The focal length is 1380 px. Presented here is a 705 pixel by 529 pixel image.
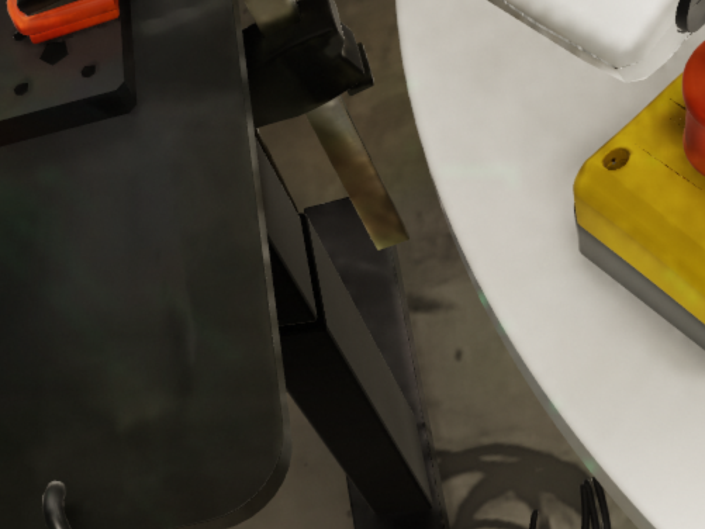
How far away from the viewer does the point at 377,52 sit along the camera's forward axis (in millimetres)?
1510

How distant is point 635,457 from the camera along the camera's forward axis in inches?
18.28

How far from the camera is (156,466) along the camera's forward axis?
0.421 metres

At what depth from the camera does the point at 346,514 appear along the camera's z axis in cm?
124.4

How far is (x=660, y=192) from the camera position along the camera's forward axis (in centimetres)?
44.2

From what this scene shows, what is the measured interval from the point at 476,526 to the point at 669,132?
80.5 cm

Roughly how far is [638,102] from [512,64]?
2.17 inches

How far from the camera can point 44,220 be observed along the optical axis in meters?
0.480

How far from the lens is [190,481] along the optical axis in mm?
416

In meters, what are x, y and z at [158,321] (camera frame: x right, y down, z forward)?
(-0.063, 0.019, 0.448)

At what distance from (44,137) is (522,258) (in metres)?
0.180

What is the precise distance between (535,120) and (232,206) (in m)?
0.144

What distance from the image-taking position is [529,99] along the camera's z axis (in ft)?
1.806

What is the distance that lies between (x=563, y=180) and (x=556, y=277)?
0.140 ft

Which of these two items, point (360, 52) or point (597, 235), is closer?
point (597, 235)

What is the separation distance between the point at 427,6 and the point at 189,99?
0.463 feet

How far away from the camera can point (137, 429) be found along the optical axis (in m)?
0.430

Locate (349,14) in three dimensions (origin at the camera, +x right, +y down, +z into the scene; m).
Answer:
(-0.003, -0.278, 1.547)

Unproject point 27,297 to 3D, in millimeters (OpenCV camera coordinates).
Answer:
(-109, 11, 465)
